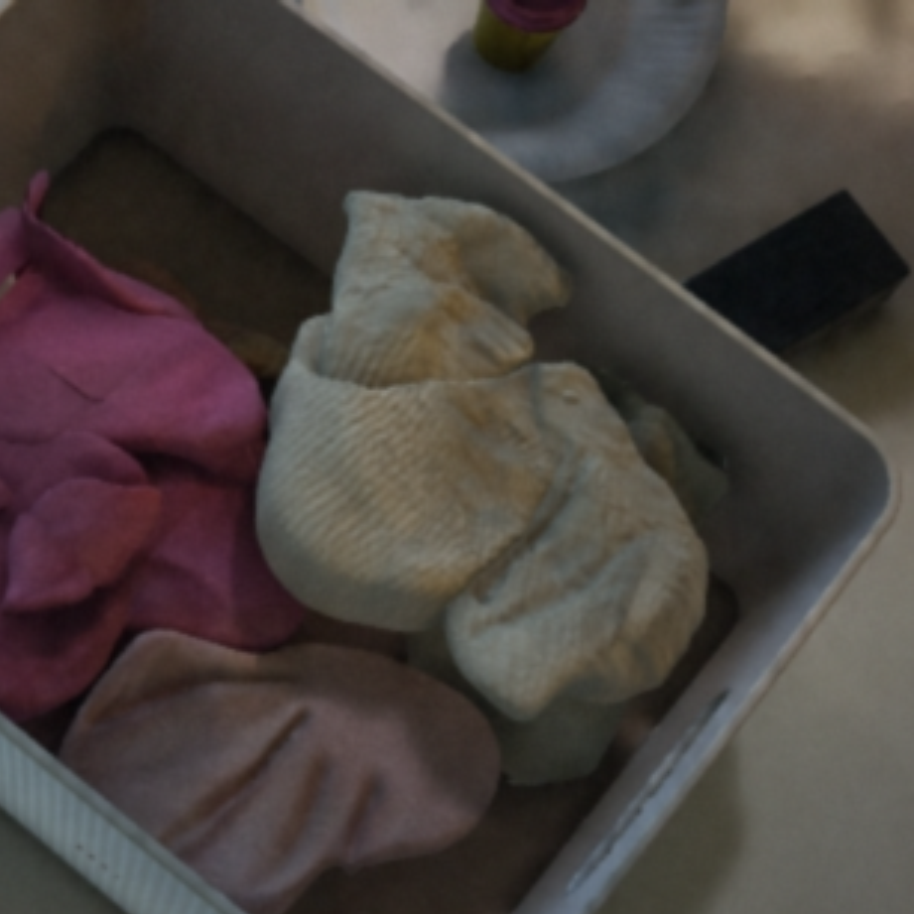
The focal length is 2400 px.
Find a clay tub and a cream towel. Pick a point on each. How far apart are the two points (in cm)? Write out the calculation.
Clay tub: pixel (486, 31), depth ~ 108.7 cm
Cream towel: pixel (593, 573), depth ~ 90.4 cm
Offset across the image ~ 24.3 cm
Depth offset = 108.7 - 90.4 = 18.3 cm
Straight-line distance = sqrt(offset across the image**2 + depth offset**2) = sqrt(24.3**2 + 18.3**2) = 30.4 cm
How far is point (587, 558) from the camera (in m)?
0.905
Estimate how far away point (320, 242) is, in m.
1.045
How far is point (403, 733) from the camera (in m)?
0.917
